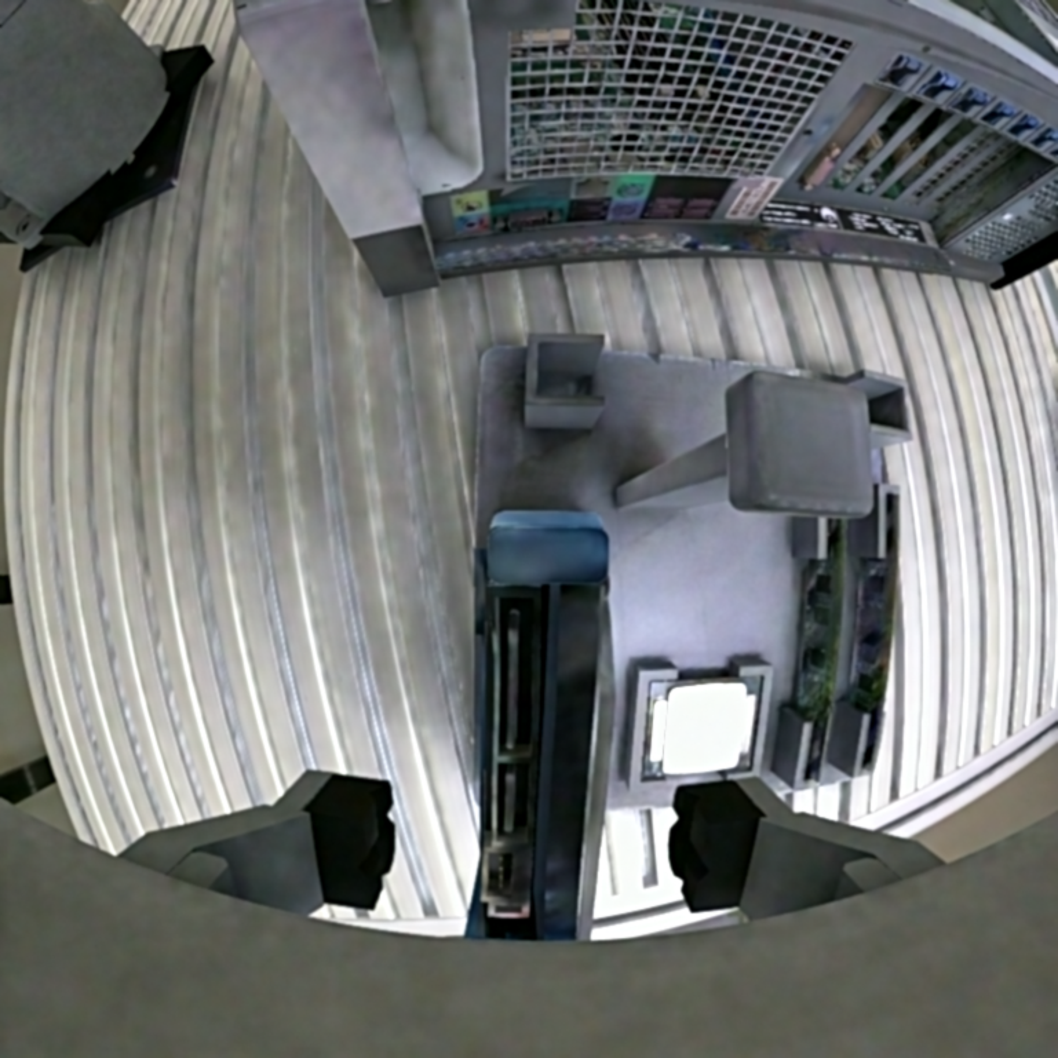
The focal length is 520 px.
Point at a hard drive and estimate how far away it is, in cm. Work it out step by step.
Position in the image: (522, 615)
Edges: (480, 724), (612, 728)
Size in pixels = sqrt((612 - 480)**2 + (728 - 724)**2) = 132 px
Physical size ~ 2.1 cm
Depth = focal length * physical size / size in pixels = 520 * 2.1 / 132 = 8.3 cm
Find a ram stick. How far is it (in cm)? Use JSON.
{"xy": [874, 630], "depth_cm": 21.0}
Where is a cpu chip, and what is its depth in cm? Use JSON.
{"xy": [708, 737], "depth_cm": 21.1}
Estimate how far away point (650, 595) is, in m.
0.226
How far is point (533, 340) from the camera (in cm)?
18.9
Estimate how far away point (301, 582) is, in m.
0.230
